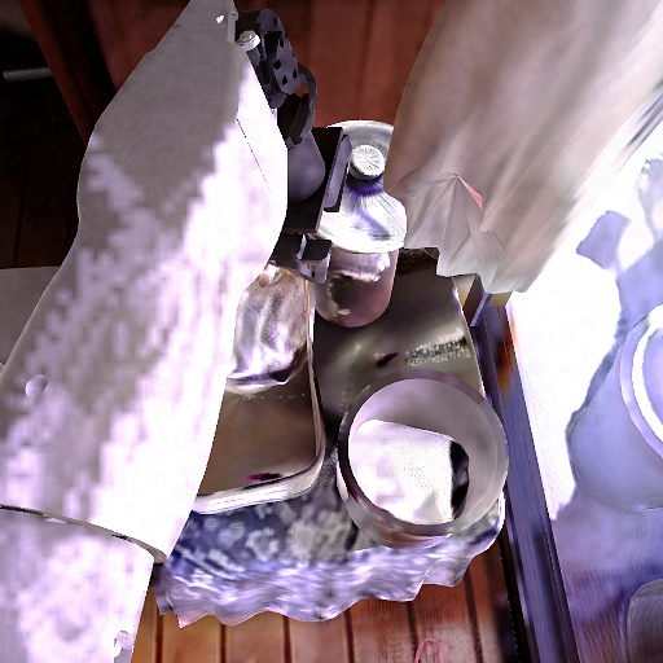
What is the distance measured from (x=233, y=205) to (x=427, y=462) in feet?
1.736

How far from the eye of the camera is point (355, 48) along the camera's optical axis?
31.69 inches

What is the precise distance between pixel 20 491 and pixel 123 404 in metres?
0.052

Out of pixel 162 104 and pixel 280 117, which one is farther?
pixel 280 117

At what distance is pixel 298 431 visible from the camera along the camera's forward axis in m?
0.939

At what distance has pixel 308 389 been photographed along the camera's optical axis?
0.965m

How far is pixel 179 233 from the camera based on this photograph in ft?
1.139

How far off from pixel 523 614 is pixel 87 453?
38.41 inches

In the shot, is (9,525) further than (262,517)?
No

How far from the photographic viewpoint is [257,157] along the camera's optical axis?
1.304ft

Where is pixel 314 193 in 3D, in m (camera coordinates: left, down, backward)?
(0.014, -0.109, -0.555)

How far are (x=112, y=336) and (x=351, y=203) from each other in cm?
49.4

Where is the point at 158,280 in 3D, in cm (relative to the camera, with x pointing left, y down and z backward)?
(8.2, -2.4, -33.0)

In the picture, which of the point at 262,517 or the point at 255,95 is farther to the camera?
the point at 262,517

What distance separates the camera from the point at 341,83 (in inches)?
33.55

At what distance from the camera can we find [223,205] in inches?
14.35

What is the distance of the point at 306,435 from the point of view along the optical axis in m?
0.937
